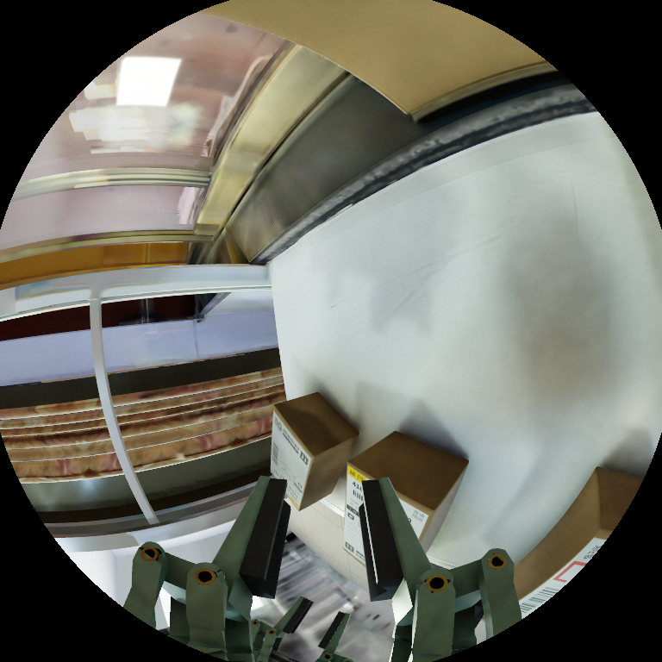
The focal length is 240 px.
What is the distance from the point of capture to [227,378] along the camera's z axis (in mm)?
815

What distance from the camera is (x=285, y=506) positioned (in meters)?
0.087

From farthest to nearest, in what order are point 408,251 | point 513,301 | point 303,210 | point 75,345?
1. point 75,345
2. point 303,210
3. point 408,251
4. point 513,301

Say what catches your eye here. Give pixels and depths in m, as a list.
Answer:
- brown box (319, 457): 0.207 m

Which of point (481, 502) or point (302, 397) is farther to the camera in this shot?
point (302, 397)

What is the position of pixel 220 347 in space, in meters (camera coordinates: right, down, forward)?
(-0.474, 0.072, 0.945)

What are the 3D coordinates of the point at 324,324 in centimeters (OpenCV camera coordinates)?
(-0.7, -0.7, 27.2)

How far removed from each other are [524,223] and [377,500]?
0.173 m

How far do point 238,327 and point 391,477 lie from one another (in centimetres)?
98.3

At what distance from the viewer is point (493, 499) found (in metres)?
0.128

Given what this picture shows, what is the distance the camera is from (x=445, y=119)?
3.84 inches

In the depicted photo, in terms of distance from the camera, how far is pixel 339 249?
240mm

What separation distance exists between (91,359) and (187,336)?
43.6cm

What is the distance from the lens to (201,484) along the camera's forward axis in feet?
2.955

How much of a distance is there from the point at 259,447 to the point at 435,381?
1220 mm

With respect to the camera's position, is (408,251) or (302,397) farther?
(302,397)

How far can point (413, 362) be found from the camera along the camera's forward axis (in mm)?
187

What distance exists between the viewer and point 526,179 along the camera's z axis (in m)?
0.096
